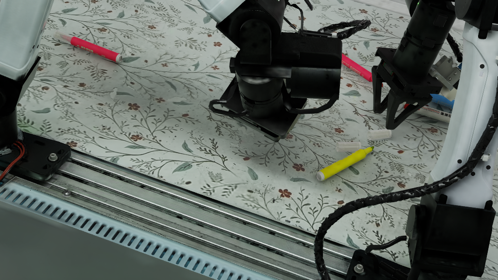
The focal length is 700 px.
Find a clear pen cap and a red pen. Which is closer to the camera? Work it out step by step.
Clear pen cap: pixel (352, 148), depth ≈ 108.1 cm
Red pen: pixel (362, 70), depth ≈ 125.6 cm
Comparison: 108.1 < 125.6
Closer: clear pen cap
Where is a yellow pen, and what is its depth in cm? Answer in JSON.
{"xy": [342, 164], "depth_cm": 104.1}
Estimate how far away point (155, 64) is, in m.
1.208
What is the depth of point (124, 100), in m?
1.117
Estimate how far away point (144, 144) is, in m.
1.040
